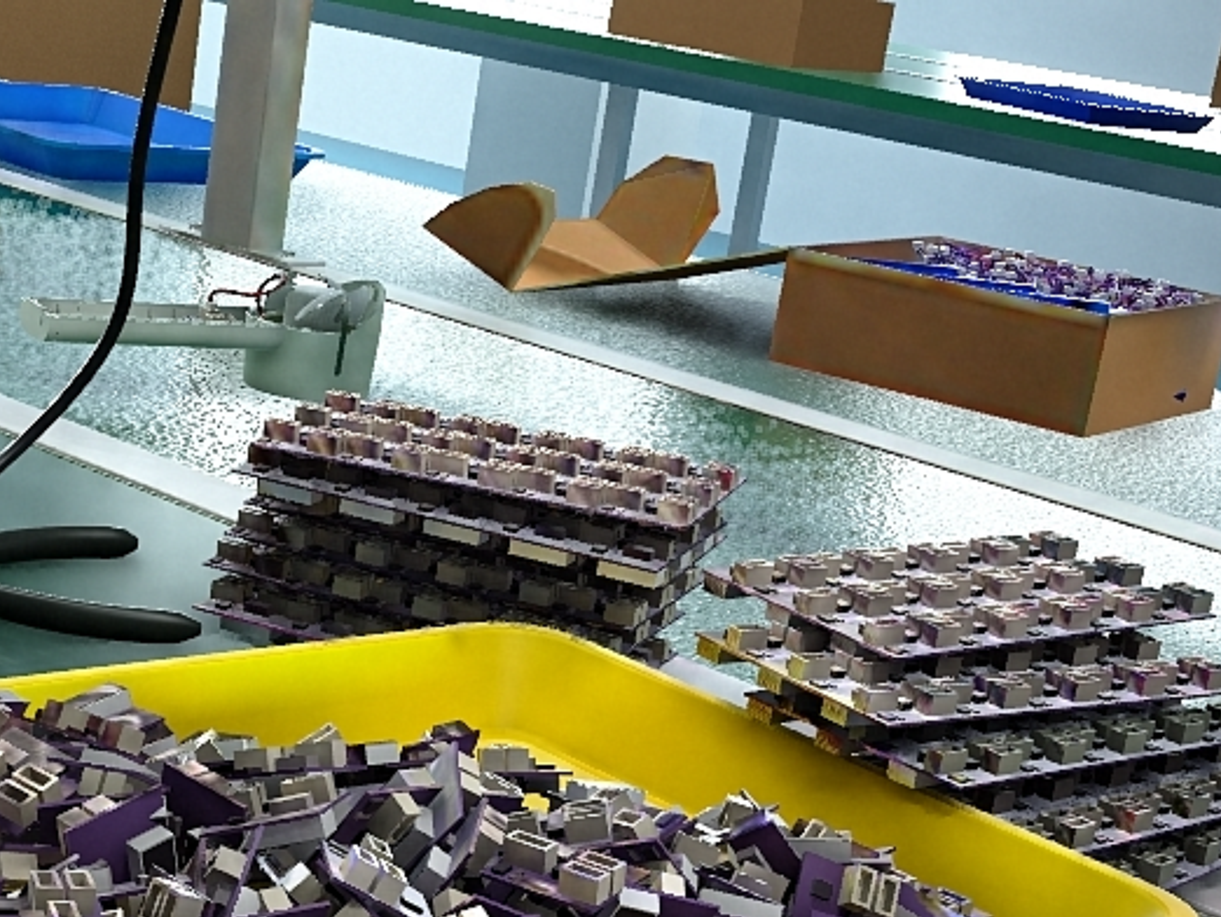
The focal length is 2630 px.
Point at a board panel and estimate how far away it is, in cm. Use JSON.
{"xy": [536, 480], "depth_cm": 81.0}
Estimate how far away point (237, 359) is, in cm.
131.9
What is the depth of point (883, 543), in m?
1.116
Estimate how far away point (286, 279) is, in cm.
124.1
